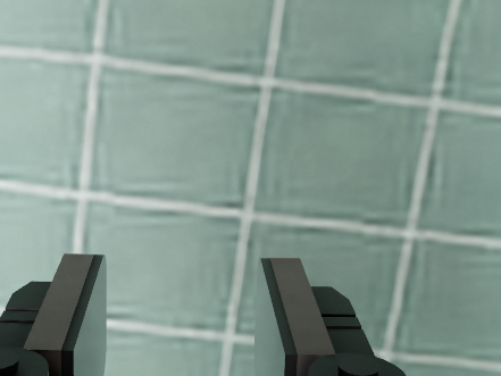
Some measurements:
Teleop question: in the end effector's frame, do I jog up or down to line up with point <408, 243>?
down
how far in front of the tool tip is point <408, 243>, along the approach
0.11 m
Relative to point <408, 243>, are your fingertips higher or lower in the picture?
lower
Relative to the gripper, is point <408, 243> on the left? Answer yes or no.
no
